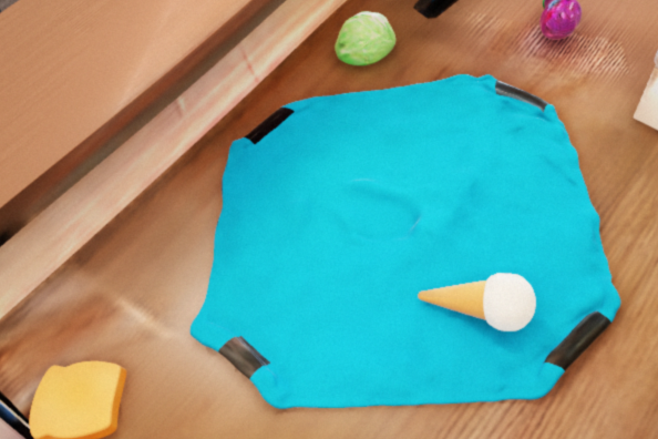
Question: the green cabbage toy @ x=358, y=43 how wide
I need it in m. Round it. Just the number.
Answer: 0.06

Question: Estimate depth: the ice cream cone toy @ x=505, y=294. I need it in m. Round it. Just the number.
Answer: 0.42

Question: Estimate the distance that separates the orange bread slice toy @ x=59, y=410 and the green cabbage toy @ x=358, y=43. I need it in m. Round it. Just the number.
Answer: 0.41

